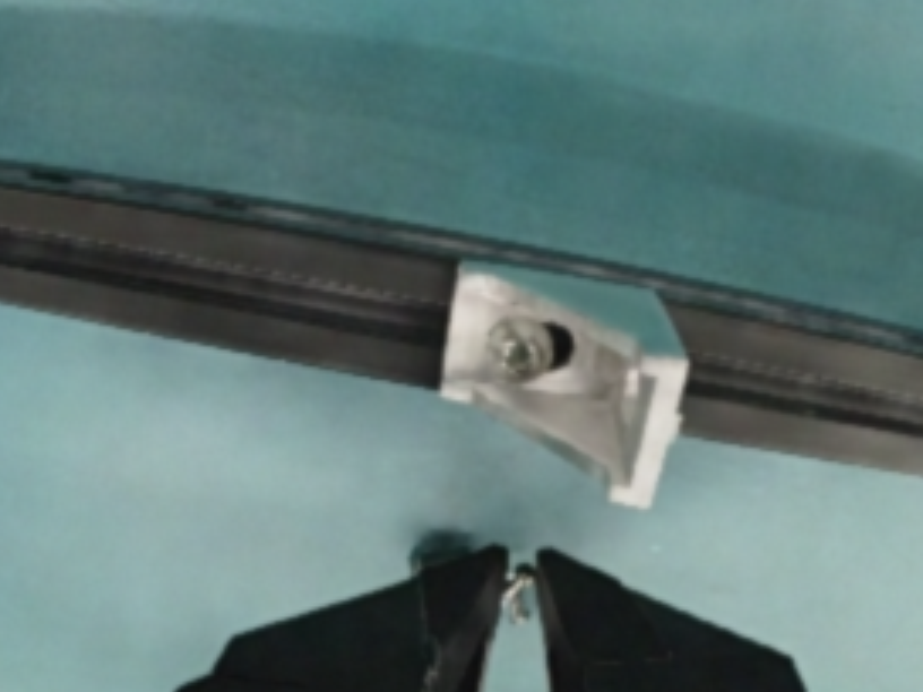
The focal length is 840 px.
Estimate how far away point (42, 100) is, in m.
0.14
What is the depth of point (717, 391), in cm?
12.4
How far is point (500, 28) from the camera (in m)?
0.14
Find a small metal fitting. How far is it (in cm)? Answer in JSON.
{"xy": [585, 422], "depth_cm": 10.9}
